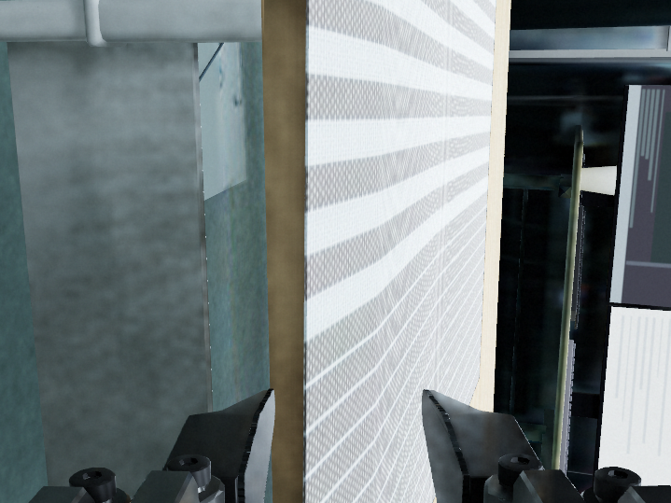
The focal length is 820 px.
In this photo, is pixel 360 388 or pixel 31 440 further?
pixel 31 440

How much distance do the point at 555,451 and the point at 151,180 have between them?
1.570 metres

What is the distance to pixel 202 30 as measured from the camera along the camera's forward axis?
621 millimetres

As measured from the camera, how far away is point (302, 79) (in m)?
0.219

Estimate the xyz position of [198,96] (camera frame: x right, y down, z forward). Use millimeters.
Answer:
(-115, -130, 686)

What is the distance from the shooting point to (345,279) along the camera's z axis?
23.6cm

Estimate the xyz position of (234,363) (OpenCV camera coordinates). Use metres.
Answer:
(-0.220, 0.244, 1.784)

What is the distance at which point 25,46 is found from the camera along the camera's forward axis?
71.4 cm

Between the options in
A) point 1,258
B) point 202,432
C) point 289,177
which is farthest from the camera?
point 1,258

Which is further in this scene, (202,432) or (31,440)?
(31,440)

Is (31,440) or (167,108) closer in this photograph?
(167,108)

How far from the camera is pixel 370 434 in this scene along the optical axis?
0.887 feet

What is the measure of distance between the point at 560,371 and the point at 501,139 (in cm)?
131.9

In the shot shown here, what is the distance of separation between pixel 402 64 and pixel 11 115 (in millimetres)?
870

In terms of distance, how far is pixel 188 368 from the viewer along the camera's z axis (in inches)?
29.09

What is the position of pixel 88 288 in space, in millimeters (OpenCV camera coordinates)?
(-227, 34, 751)

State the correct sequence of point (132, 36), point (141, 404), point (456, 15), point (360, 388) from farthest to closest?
point (141, 404) → point (132, 36) → point (456, 15) → point (360, 388)

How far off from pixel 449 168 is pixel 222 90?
49.99 inches

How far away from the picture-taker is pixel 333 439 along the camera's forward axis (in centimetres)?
23.6

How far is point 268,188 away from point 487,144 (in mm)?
413

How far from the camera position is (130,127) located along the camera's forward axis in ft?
2.306

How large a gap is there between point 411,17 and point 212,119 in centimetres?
134.1

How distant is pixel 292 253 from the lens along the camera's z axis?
0.231 m
